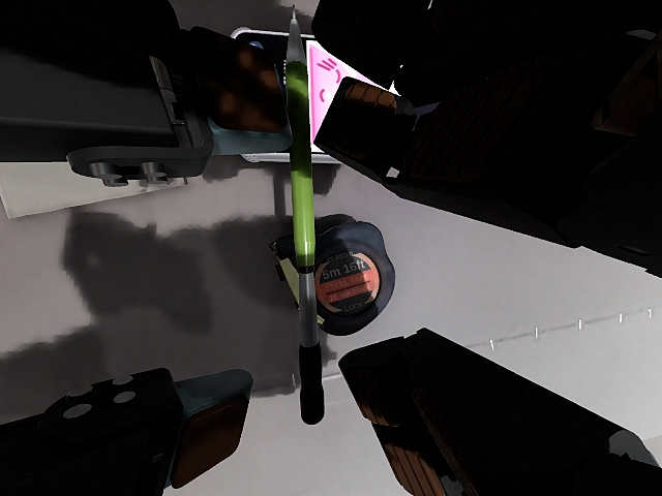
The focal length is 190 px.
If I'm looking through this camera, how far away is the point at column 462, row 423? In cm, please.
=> 3.2
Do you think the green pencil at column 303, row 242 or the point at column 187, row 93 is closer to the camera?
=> point at column 187, row 93
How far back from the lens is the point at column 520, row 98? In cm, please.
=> 2.6
